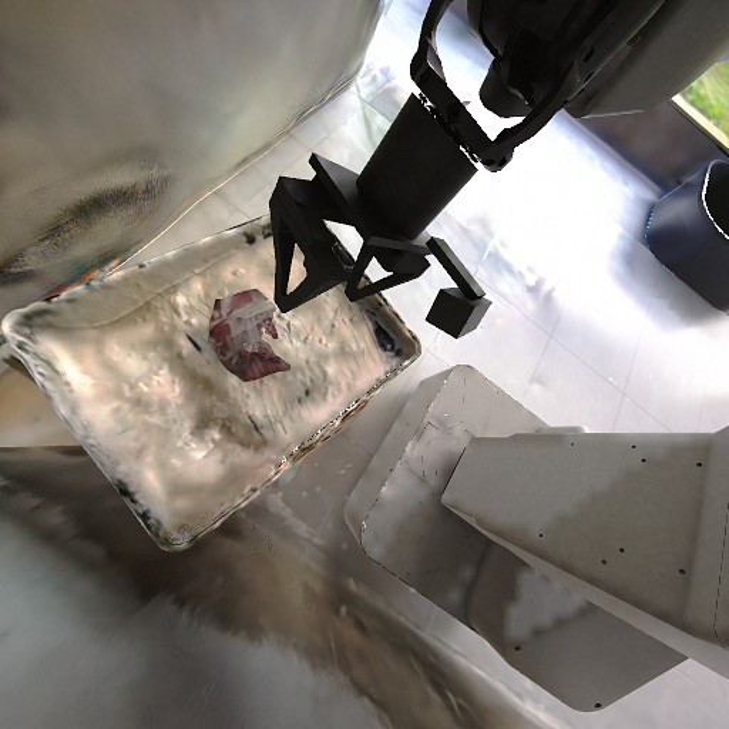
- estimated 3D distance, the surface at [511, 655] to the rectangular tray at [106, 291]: 79.7 centimeters.
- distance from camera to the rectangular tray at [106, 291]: 29.3 centimeters.
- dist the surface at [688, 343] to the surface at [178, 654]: 207.0 centimeters.
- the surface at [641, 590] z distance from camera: 24.4 centimeters.
